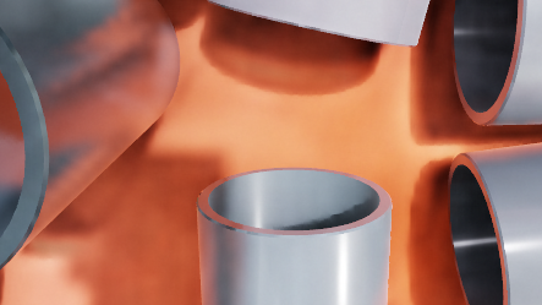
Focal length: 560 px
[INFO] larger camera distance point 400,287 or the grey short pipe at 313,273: point 400,287
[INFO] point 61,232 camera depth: 109 millimeters
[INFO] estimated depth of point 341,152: 103 millimeters
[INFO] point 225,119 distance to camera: 102 millimeters
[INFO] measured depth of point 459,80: 92 millimeters
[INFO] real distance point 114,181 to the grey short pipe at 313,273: 47 millimeters
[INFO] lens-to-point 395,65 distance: 98 millimeters
